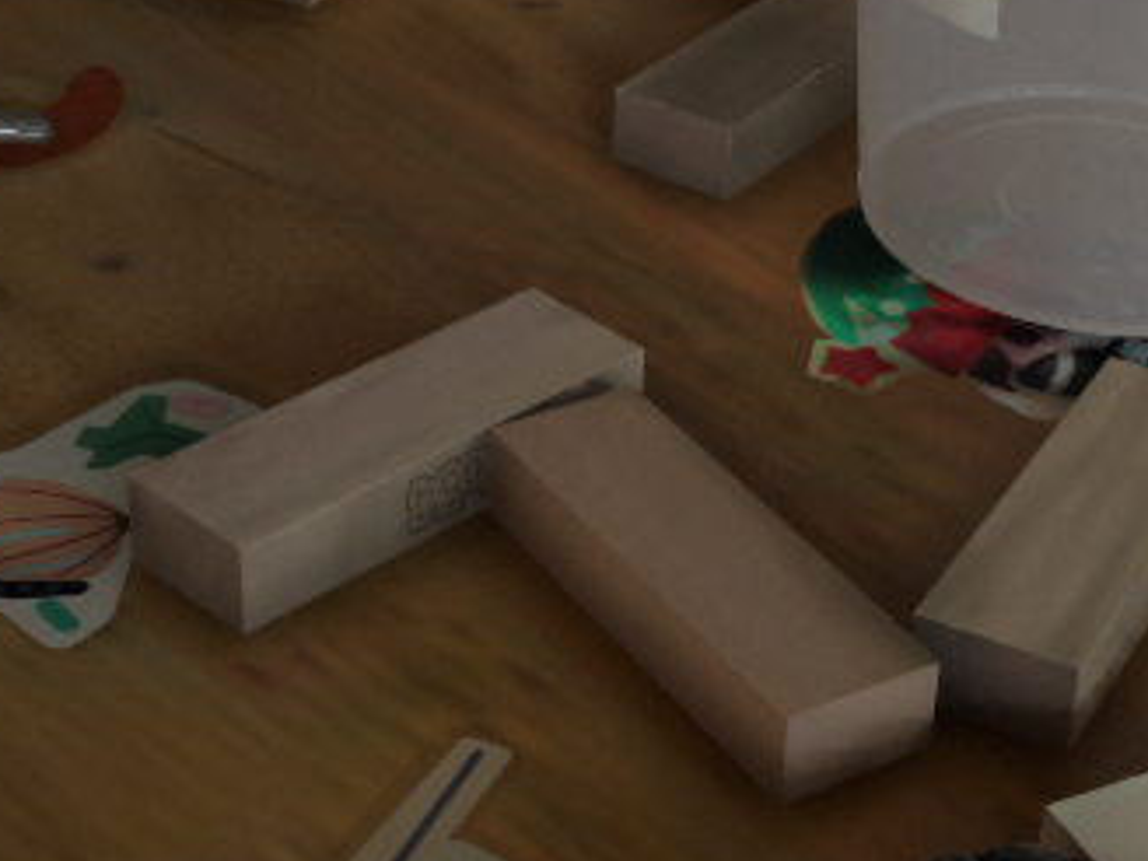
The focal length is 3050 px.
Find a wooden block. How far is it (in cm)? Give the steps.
Pixel: (666, 537)
Opposite edges: (637, 659), (778, 518)
Span in pixels = sqrt((778 - 637)**2 + (659 - 518)**2) = 199 px
Actual span ~ 2.8 cm
Depth = focal length * actual span / span in pixels = 3050 * 2.8 / 199 = 42.9 cm
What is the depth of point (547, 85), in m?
0.56
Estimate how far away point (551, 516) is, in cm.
42.5
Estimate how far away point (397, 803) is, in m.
0.39
